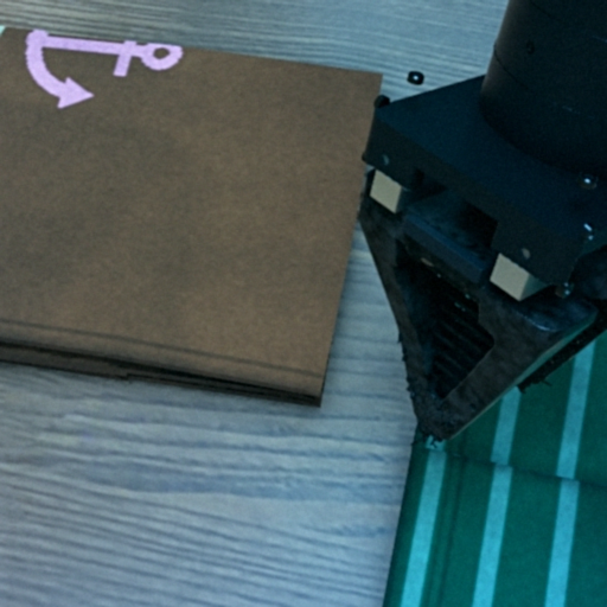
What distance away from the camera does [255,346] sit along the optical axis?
15.74 inches

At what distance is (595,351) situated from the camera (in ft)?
1.331

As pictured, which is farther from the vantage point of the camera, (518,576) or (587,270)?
(518,576)

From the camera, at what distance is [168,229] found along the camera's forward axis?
0.422 meters

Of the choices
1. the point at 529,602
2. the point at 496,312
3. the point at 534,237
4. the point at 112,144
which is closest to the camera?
the point at 534,237

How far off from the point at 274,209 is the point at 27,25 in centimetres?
17.3

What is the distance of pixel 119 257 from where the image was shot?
0.418 meters

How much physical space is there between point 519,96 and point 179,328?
20.3 centimetres

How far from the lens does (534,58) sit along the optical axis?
0.763 ft

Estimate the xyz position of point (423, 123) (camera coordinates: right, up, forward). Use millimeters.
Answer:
(30, 45, 246)

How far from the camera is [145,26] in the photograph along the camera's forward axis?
1.606 ft

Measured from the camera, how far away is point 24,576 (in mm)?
385

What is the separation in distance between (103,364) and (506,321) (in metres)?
0.214

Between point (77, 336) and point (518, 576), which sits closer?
point (518, 576)

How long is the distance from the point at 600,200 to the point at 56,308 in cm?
25.0

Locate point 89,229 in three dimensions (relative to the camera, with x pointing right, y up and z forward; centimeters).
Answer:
(-9.2, 3.2, 42.4)

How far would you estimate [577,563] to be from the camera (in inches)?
14.50

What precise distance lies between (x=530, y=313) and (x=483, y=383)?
39 mm

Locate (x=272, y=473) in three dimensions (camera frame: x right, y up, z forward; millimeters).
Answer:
(-13, -68, 397)

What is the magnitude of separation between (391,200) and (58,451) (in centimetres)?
21.4

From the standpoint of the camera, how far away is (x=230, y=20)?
19.23 inches

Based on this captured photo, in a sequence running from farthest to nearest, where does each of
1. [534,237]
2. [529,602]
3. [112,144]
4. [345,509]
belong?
[112,144] > [345,509] > [529,602] > [534,237]

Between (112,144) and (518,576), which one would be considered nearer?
(518,576)
